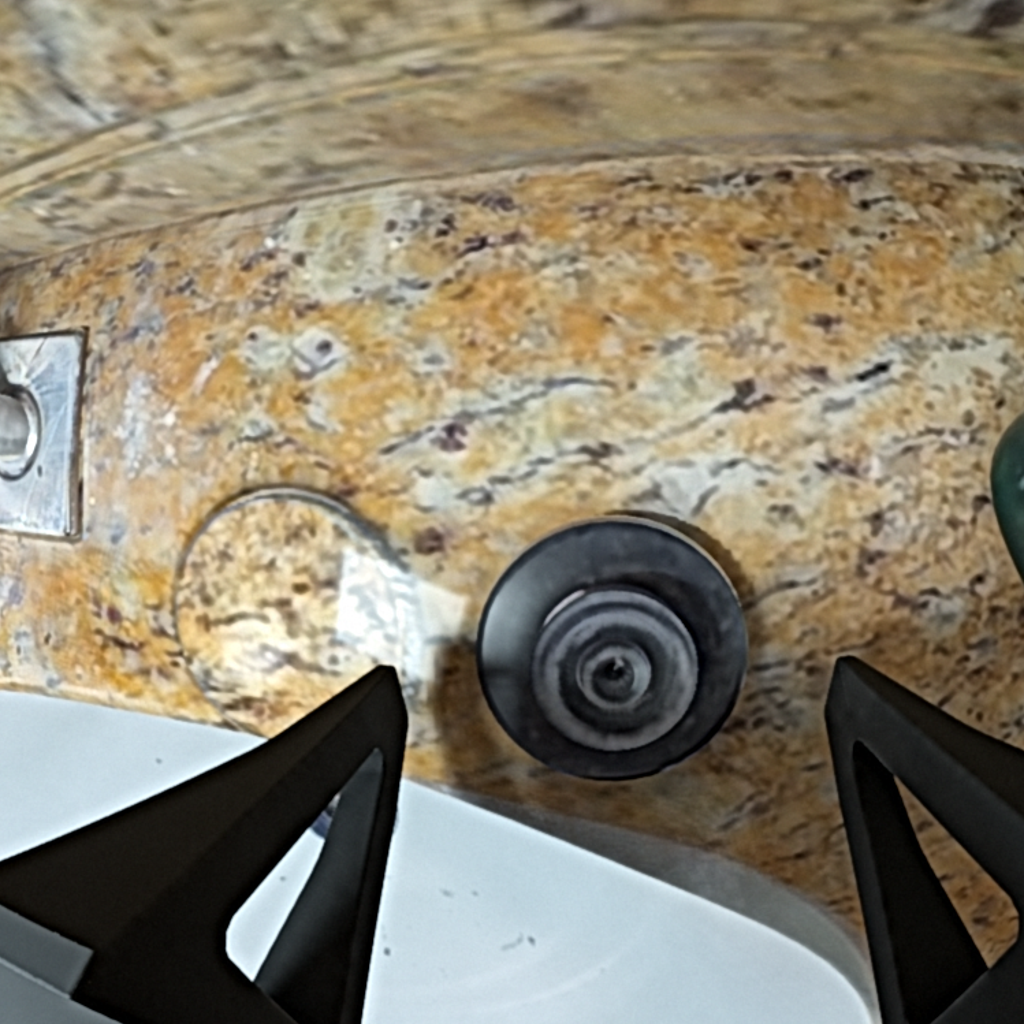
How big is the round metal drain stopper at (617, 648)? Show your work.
Actual span ≈ 4.7 cm
Edges: (476, 648), (747, 648)
Span in pixels = 747 - 476 = 271 px
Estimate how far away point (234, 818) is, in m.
0.053
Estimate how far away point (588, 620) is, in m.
0.103
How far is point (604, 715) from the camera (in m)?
0.101
